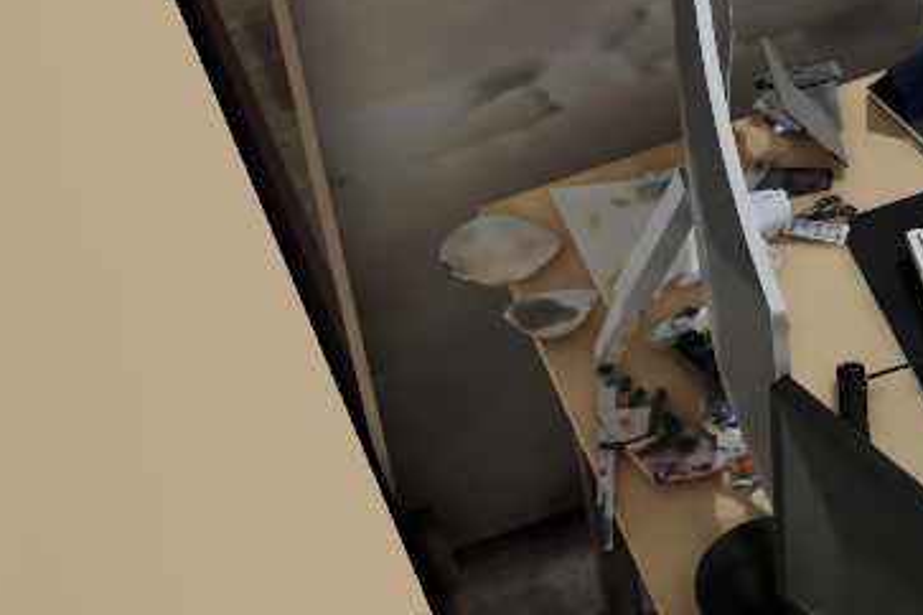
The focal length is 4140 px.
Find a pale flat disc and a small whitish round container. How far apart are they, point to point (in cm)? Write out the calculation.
Pale flat disc: at (492, 252), depth ≈ 432.6 cm
Small whitish round container: at (558, 316), depth ≈ 422.2 cm
Difference across the image ≈ 9.5 cm
Depth difference = 432.6 − 422.2 = 10.4 cm
Distance = √(difference across the image² + depth difference²) = √(9.5² + 10.4²) = 14.1 cm
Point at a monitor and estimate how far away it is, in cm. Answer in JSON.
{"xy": [751, 318], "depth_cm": 371.5}
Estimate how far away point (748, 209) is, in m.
3.68
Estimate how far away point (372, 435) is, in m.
4.95
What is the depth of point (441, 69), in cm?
439.5
